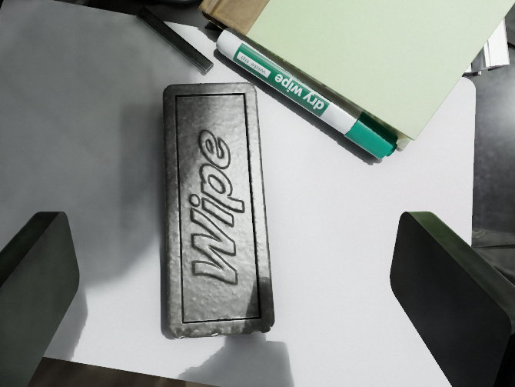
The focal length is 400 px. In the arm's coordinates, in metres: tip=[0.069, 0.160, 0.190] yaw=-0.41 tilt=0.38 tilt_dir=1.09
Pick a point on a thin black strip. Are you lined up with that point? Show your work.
Thin black strip: at (189, 54)
Where the gripper would land: (222, 200)
Gap right in the image ≈ -0.018 m
Gap up in the image ≈ 0.085 m
Image right, in the arm's axes = (cos(yaw), sin(yaw)) = (cos(-0.41), sin(-0.41)) = (0.917, -0.399)
Image up, in the arm's axes = (-sin(yaw), cos(yaw)) = (0.399, 0.917)
Move = gap right · image right + gap up · image up = -0.018 · (0.917, -0.399) + 0.085 · (0.399, 0.917) = (0.017, 0.085) m
New position = tip + move = (0.069, 0.160) + (0.017, 0.085) = (0.086, 0.245) m
Length of the move = √(0.017² + 0.085²) = 0.087 m
Lined up (within 0.02 m)? 0.087 ≥ 0.02, so no
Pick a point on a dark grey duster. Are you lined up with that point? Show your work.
Dark grey duster: at (210, 180)
Where the gripper would land: (222, 200)
Gap right in the image ≈ -0.006 m
Gap up in the image ≈ 0.009 m
Image right, in the arm's axes = (cos(yaw), sin(yaw)) = (cos(-0.41), sin(-0.41)) = (0.917, -0.399)
Image up, in the arm's axes = (-sin(yaw), cos(yaw)) = (0.399, 0.917)
Move = gap right · image right + gap up · image up = -0.006 · (0.917, -0.399) + 0.009 · (0.399, 0.917) = (-0.002, 0.011) m
New position = tip + move = (0.069, 0.160) + (-0.002, 0.011) = (0.067, 0.171) m
Length of the move = √((-0.002)² + 0.011²) = 0.011 m
Lined up (within 0.02 m)? 0.011 < 0.02, so yes
